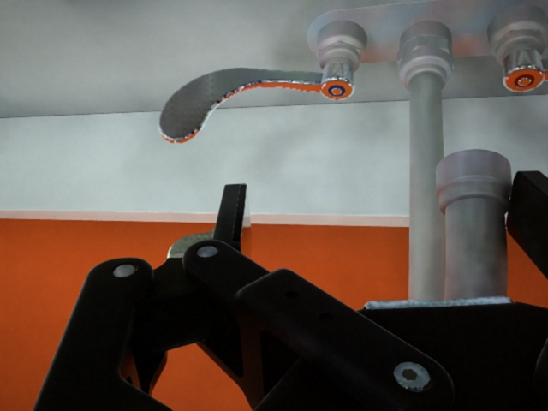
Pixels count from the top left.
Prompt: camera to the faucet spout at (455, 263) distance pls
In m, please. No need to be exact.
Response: 0.15 metres

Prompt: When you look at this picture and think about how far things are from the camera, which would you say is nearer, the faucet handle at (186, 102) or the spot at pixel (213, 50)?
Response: the faucet handle at (186, 102)

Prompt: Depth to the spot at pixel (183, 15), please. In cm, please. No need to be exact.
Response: 35 centimetres

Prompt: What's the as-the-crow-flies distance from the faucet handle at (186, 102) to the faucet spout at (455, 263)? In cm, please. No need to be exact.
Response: 20 centimetres

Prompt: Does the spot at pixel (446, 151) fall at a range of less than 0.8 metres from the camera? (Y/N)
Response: Y

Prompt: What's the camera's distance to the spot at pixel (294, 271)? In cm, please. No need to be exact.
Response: 37 centimetres

